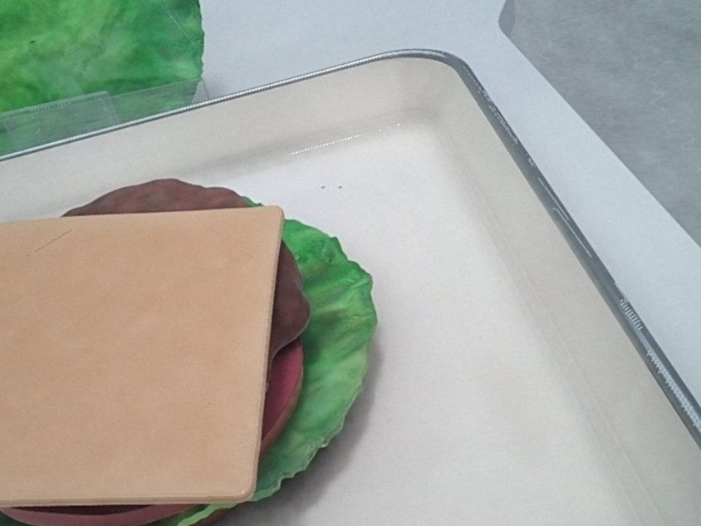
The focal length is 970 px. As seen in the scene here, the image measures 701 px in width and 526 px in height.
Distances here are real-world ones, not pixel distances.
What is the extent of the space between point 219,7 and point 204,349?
0.344 m

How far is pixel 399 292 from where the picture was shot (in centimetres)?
28.2

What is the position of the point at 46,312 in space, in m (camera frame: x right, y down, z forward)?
(-0.069, 0.011, 0.220)

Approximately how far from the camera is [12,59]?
39.1cm

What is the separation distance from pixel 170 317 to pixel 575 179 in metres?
0.158

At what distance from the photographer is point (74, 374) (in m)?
0.203

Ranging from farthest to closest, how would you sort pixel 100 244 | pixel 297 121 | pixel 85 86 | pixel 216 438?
1. pixel 85 86
2. pixel 297 121
3. pixel 100 244
4. pixel 216 438

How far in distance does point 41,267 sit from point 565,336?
0.130m

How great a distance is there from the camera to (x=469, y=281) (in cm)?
28.0

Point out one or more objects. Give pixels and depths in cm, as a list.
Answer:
- cheese slice [124, 321]: 21.3 cm

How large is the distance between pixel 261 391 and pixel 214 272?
0.041 meters

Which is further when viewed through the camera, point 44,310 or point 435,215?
point 435,215

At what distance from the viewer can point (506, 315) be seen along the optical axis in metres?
0.265

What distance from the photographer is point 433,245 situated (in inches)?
11.70

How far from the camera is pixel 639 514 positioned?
20.5cm

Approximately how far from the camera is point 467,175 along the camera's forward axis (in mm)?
319

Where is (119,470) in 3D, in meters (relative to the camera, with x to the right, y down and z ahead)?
(-0.043, 0.039, 0.181)
